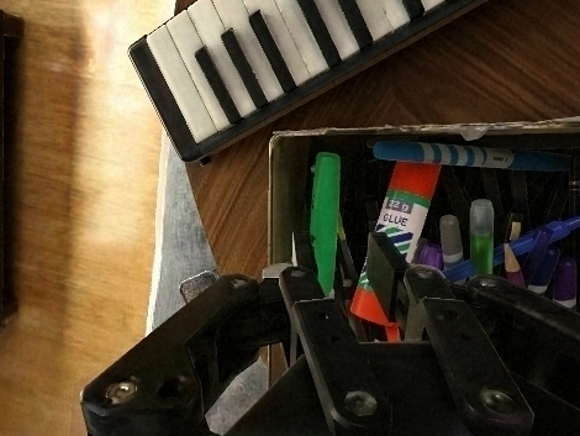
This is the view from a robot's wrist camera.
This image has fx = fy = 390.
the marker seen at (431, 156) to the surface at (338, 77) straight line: 8.3 cm
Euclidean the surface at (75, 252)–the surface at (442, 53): 159.6 cm
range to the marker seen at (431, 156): 21.5 cm
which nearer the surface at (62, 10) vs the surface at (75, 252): The surface at (62, 10)
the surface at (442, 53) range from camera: 27.3 cm
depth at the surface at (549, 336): 10.4 cm
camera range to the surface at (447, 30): 26.9 cm
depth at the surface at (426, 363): 8.9 cm
